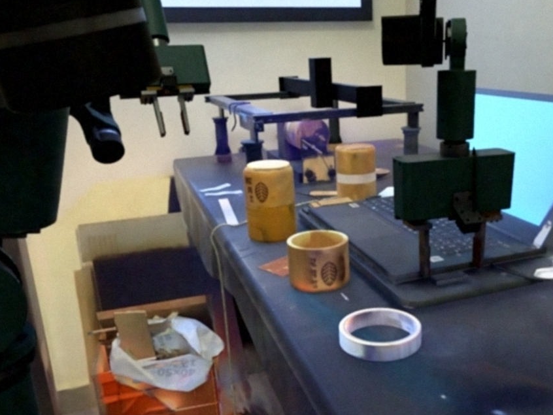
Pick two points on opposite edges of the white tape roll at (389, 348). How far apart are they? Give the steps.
Real size ≈ 9.1 cm
Opposite edges: (339, 334), (421, 334)
Apparent size = 421 - 339 = 82 px
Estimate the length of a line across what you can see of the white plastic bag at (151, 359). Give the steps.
Real size ≈ 17.1 cm
Opposite edges: (147, 382), (159, 319)
Apparent size = sqrt((159 - 147)^2 + (382 - 319)^2) = 64 px
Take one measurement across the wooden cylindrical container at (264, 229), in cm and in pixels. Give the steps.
Real size ≈ 8.5 cm
Opposite edges: (247, 224), (296, 221)
Apparent size = sqrt((296 - 247)^2 + (224 - 221)^2) = 49 px
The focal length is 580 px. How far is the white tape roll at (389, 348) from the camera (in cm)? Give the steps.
Distance = focal length * real size / apparent size = 580 * 9.1 / 82 = 64.4 cm
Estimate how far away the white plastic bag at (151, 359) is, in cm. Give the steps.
Distance = focal length * real size / apparent size = 580 * 17.1 / 64 = 155.0 cm
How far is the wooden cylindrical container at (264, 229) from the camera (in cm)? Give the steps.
Distance = focal length * real size / apparent size = 580 * 8.5 / 49 = 100.6 cm
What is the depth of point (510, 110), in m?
1.035
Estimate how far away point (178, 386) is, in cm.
154.7
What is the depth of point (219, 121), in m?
1.707
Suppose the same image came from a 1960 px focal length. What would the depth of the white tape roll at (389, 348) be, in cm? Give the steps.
Distance = focal length * real size / apparent size = 1960 * 9.1 / 82 = 217.5 cm
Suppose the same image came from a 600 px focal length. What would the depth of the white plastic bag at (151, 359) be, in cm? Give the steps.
Distance = focal length * real size / apparent size = 600 * 17.1 / 64 = 160.3 cm
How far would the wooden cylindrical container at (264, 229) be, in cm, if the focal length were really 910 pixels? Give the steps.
Distance = focal length * real size / apparent size = 910 * 8.5 / 49 = 157.9 cm
